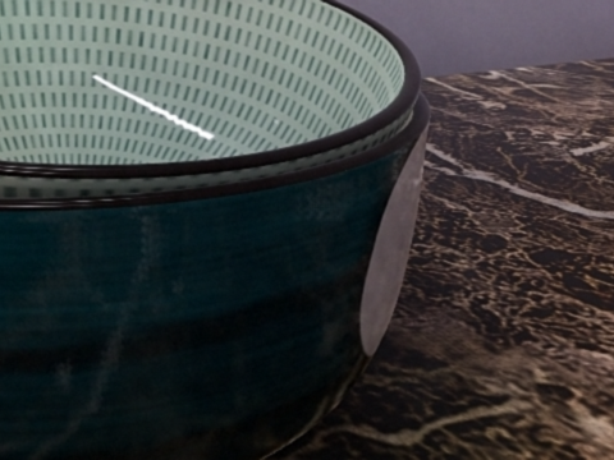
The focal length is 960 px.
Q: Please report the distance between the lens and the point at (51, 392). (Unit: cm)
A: Approximately 11.6 cm
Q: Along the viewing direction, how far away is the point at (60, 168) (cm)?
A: Approximately 10.7 cm
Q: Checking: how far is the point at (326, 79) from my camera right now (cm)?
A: Approximately 18.5 cm
